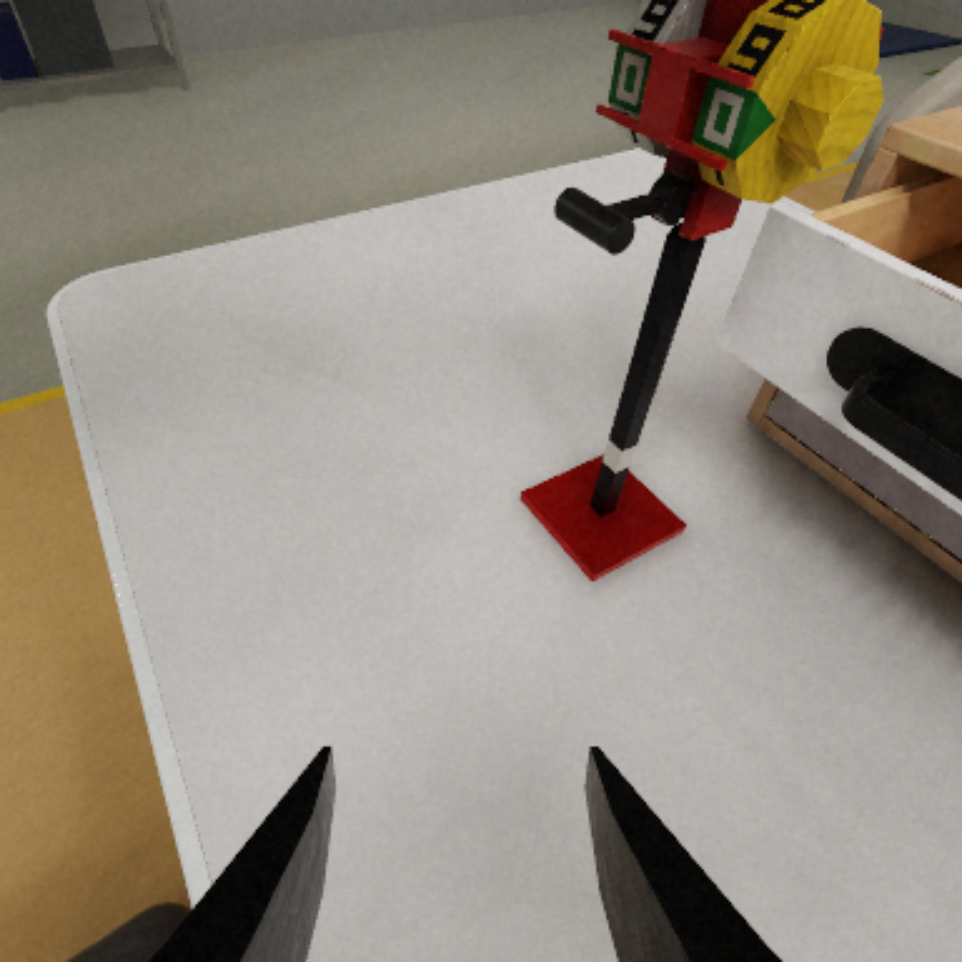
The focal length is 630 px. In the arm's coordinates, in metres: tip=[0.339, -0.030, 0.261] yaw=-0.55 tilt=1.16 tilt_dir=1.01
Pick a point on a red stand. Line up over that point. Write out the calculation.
Red stand: at (620, 527)
Spot straight below the gripper: (445, 932)
Error right in the image ≈ 0.108 m
Error up in the image ≈ 0.208 m
Image right, in the arm's axes = (cos(yaw), sin(yaw)) = (cos(-0.55), sin(-0.55)) = (0.853, -0.523)
Image up, in the arm's axes = (-sin(yaw), cos(yaw)) = (0.523, 0.853)
Move = error right * image right + error up * image up = 0.108 * (0.853, -0.523) + 0.208 * (0.523, 0.853) = (0.201, 0.121) m
Goal = tip + move = (0.339, -0.030) + (0.201, 0.121) = (0.540, 0.091) m
Length of the move = sqrt(0.201^2 + 0.121^2) = 0.235 m
Already lined up (within 0.02 m)? 0.235 >= 0.02, so no
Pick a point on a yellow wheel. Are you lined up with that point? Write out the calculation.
Yellow wheel: at (760, 141)
Spot straight below the gripper: (445, 932)
Error right in the image ≈ 0.100 m
Error up in the image ≈ 0.188 m
Image right, in the arm's axes = (cos(yaw), sin(yaw)) = (cos(-0.55), sin(-0.55)) = (0.853, -0.523)
Image up, in the arm's axes = (-sin(yaw), cos(yaw)) = (0.523, 0.853)
Move = error right * image right + error up * image up = 0.100 * (0.853, -0.523) + 0.188 * (0.523, 0.853) = (0.184, 0.108) m
Goal = tip + move = (0.339, -0.030) + (0.184, 0.108) = (0.523, 0.078) m
Length of the move = sqrt(0.184^2 + 0.108^2) = 0.213 m
Lined up (within 0.02 m)? 0.213 >= 0.02, so no
